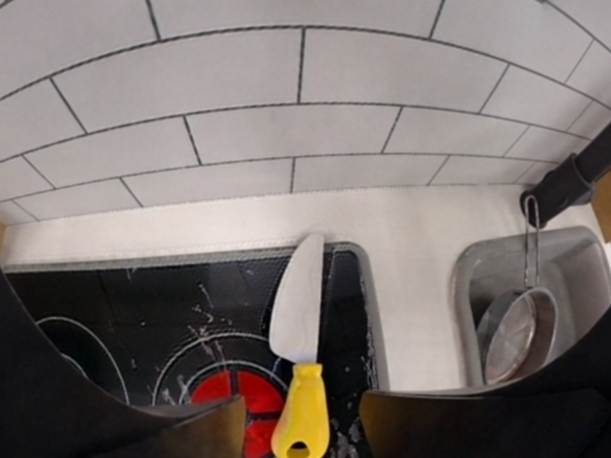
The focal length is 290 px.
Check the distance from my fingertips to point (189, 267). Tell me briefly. approx 9.8 cm
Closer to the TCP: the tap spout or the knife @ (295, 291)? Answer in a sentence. My pick is the knife.
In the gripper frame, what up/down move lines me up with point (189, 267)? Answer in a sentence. You'd move 2.7 cm up.
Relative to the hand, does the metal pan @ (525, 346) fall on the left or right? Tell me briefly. Going by the photo, right.
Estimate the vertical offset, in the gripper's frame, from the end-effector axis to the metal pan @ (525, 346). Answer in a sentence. Move the gripper 6.5 cm down.
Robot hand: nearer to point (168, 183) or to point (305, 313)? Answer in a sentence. Closest is point (305, 313).
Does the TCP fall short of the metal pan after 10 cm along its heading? no
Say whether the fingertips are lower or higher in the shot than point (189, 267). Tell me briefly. The fingertips are lower in the shot.
